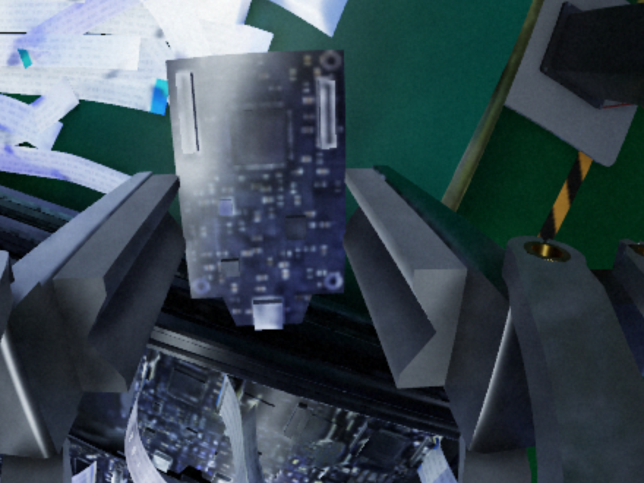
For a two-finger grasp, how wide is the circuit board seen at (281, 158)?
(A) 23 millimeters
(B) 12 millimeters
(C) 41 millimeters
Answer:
C
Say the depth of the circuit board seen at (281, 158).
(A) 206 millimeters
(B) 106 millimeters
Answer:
B
